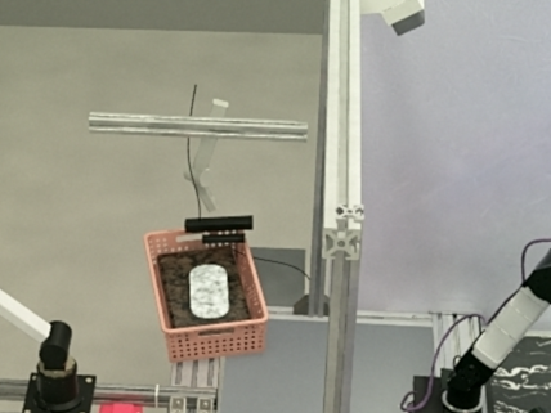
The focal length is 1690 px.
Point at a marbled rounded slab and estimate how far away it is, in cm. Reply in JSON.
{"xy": [215, 305], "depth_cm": 328.8}
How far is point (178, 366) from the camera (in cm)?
324.9
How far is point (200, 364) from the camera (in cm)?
323.7
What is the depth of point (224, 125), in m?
3.118
